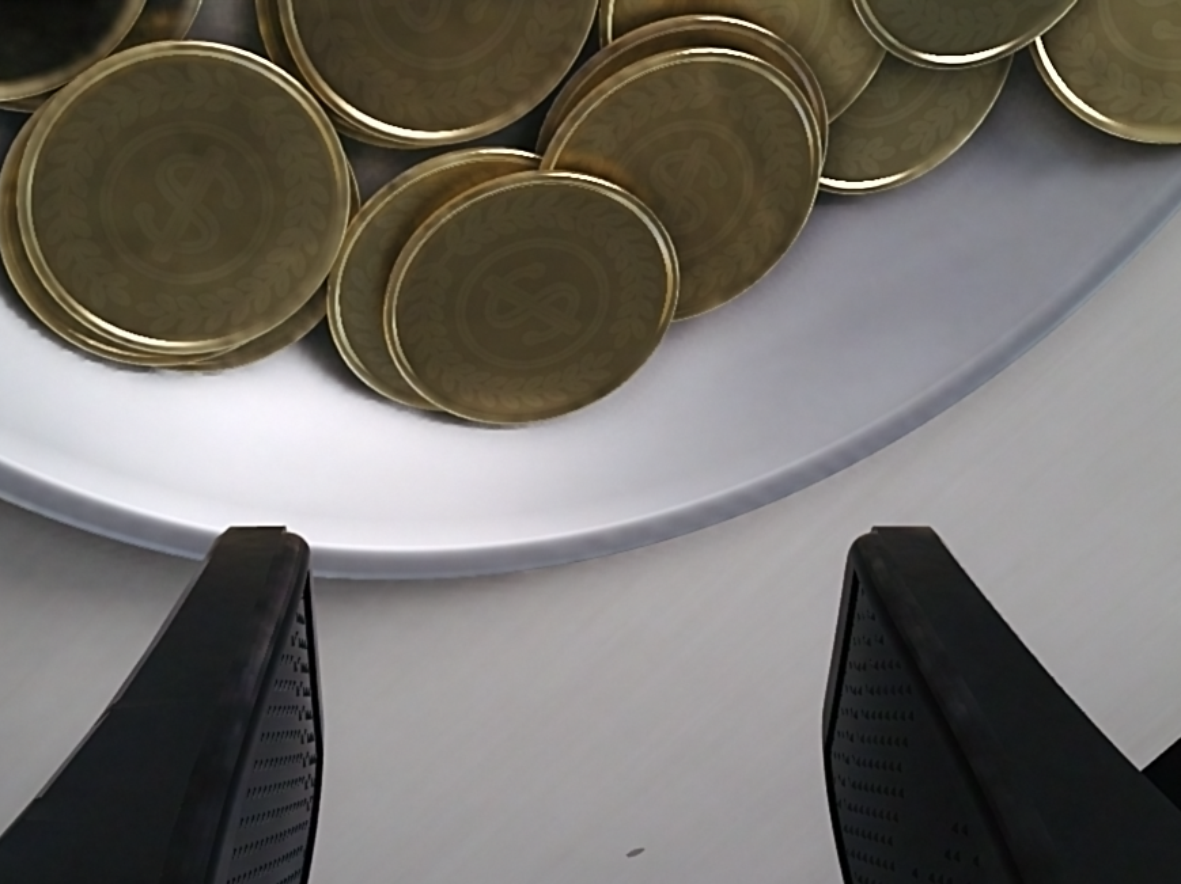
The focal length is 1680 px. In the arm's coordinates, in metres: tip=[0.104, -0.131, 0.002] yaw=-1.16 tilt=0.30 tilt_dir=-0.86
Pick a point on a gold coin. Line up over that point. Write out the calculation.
Gold coin: at (547, 329)
Spot straight below the gripper: (371, 252)
Offset right in the image ≈ 0.019 m
Offset up in the image ≈ -0.012 m
Image right, in the arm's axes = (cos(yaw), sin(yaw)) = (cos(-1.16), sin(-1.16)) = (0.399, -0.917)
Image up, in the arm's axes = (-sin(yaw), cos(yaw)) = (0.917, 0.399)
Move = offset right × image right + offset up × image up = 0.019 × (0.399, -0.917) + (-0.012) × (0.917, 0.399) = (-0.003, -0.022) m
Goal = tip + move = (0.104, -0.131) + (-0.003, -0.022) = (0.101, -0.153) m
Length of the move = √((-0.003)² + (-0.022)²) = 0.022 m
Lined up already (within 0.02 m)? 0.022 ≥ 0.02, so no
